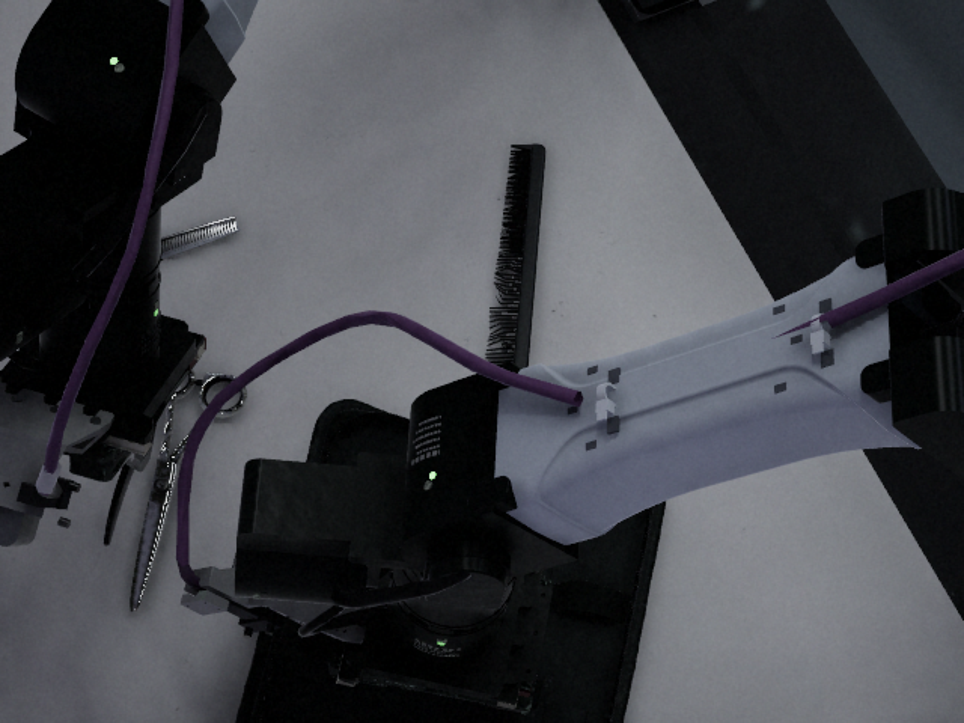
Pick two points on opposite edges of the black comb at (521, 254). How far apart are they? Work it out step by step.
True size ≈ 2.4 cm
Endpoints: (498, 253), (537, 256)
Apparent size = √((537 − 498)² + (256 − 253)²) = 39 px
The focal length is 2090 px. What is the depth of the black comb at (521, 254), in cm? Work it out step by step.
Distance = focal length × true size / apparent size = 2090 × 2.4 / 39 = 128.6 cm
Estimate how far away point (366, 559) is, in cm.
89.3
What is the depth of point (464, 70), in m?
1.303
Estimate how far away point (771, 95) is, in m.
1.288
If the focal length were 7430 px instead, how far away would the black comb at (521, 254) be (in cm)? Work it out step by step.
Distance = focal length × true size / apparent size = 7430 × 2.4 / 39 = 457.2 cm
